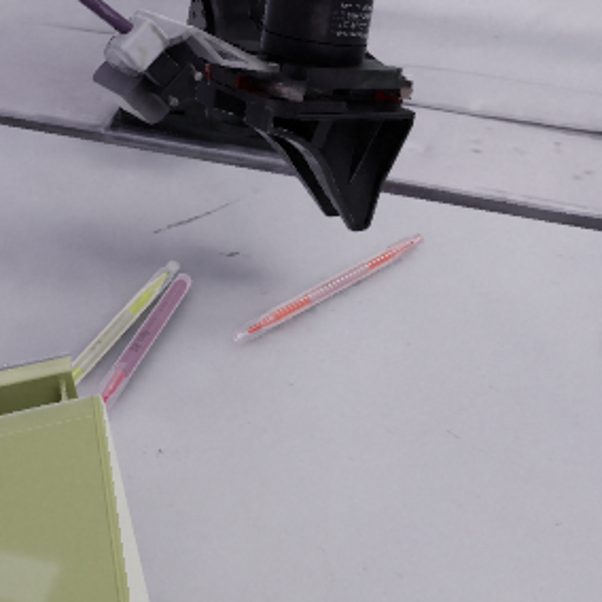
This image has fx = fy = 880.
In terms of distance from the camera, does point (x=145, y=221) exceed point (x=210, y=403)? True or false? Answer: True.
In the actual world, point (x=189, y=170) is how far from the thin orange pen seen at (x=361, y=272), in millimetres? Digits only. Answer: 171
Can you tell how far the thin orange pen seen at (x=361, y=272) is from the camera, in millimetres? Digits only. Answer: 594
